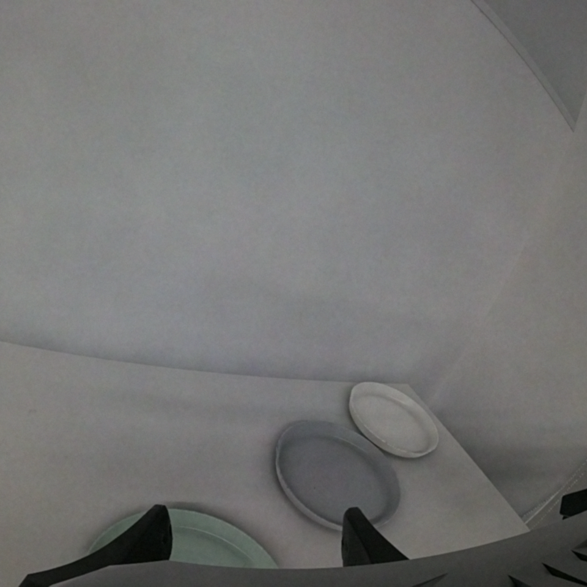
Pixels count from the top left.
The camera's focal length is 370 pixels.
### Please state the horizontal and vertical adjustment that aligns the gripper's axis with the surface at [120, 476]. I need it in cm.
left by 15.4 and down by 11.6

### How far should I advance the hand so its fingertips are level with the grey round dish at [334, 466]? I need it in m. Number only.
0.320

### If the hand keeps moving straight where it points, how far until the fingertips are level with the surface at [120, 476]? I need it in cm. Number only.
19.4

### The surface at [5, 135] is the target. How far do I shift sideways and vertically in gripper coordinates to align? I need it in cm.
left by 28.4 and up by 24.8

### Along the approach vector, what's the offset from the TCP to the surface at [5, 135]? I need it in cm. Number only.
19.4

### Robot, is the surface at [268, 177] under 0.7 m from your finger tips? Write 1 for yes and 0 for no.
1

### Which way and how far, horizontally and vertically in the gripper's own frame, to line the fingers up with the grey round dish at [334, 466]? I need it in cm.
right by 8.8 and down by 17.3

